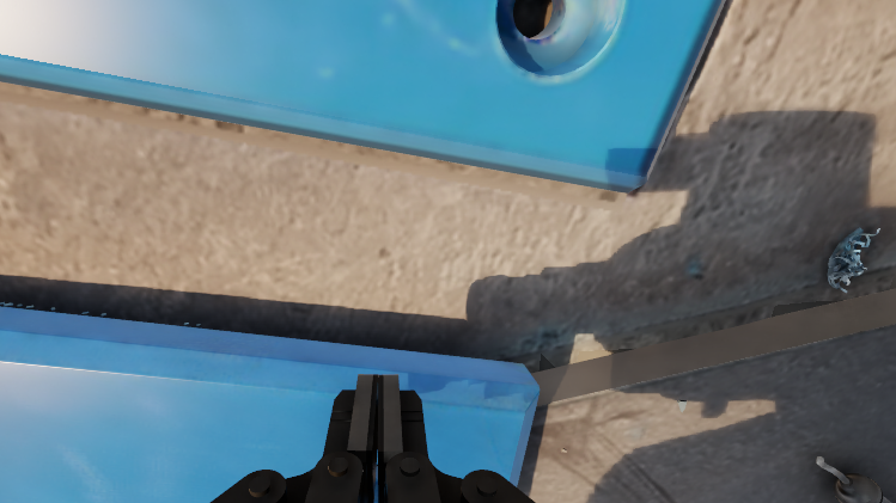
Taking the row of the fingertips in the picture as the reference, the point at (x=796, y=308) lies above it.
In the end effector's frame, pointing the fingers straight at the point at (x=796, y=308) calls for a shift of 21.3 centimeters to the right and 1.1 centimeters down.
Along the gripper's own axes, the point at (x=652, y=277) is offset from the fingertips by 13.1 centimeters to the right, 0.9 centimeters up and 8.7 centimeters forward.
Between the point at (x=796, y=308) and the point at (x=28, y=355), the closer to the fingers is the point at (x=28, y=355).
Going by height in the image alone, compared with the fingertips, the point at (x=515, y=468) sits lower.
